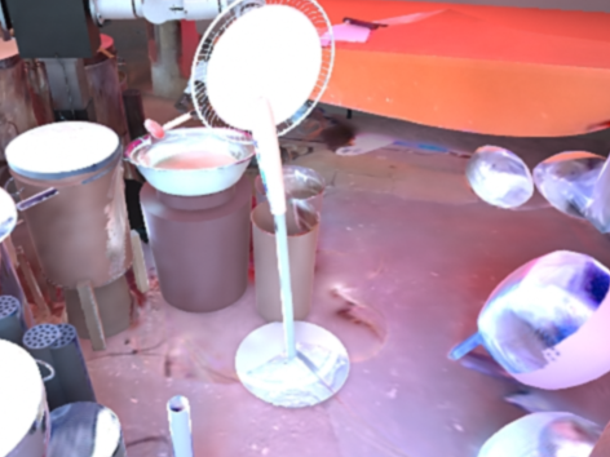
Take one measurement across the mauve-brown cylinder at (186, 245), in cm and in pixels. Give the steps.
Real size ≈ 41.5 cm
Opposite edges: (149, 248), (249, 241)
Apparent size = √((249 − 149)² + (248 − 241)²) = 100 px
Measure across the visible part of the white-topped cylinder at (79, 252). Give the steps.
Real size ≈ 42.9 cm
Opposite edges: (38, 260), (140, 241)
Apparent size = √((140 − 38)² + (260 − 241)²) = 104 px
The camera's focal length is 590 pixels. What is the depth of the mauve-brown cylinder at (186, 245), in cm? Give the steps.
Distance = focal length × real size ÷ apparent size = 590 × 41.5 ÷ 100 = 244.8 cm
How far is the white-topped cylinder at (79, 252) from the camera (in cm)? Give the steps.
Distance = focal length × real size ÷ apparent size = 590 × 42.9 ÷ 104 = 243.4 cm
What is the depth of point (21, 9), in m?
2.206
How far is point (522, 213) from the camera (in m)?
3.170
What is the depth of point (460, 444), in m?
2.033
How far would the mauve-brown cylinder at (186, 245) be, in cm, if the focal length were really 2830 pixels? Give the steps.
Distance = focal length × real size ÷ apparent size = 2830 × 41.5 ÷ 100 = 1174.5 cm
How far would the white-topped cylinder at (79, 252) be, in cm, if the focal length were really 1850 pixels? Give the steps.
Distance = focal length × real size ÷ apparent size = 1850 × 42.9 ÷ 104 = 763.1 cm
